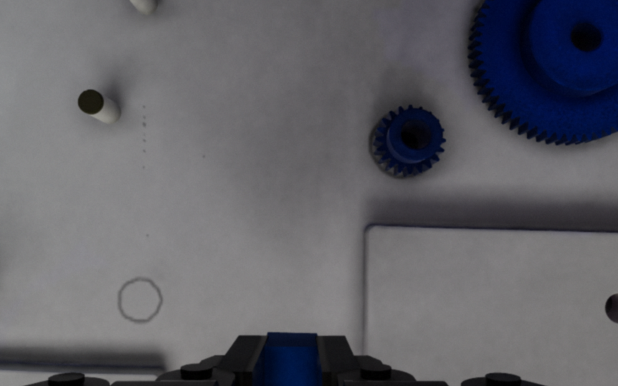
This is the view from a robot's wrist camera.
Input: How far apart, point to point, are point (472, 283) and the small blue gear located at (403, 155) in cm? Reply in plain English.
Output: ~4.4 cm
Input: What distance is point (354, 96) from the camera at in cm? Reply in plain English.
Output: Roughly 19.5 cm.
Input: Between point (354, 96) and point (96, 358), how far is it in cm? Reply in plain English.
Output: Looks like 12.1 cm.
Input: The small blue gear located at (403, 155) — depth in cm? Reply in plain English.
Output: Its depth is about 17.4 cm.
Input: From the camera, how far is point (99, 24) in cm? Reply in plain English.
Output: Roughly 19.8 cm.
